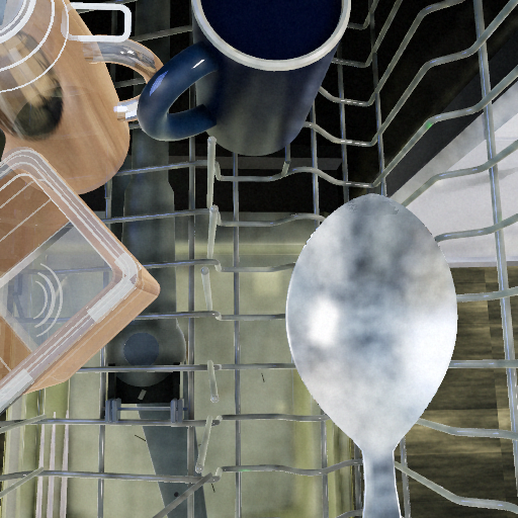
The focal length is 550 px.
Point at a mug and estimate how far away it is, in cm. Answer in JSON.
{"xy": [255, 98], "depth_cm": 26.8}
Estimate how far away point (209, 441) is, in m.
0.691
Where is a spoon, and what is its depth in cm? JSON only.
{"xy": [340, 289], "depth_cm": 14.1}
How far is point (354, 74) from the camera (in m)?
0.691
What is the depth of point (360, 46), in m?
0.663
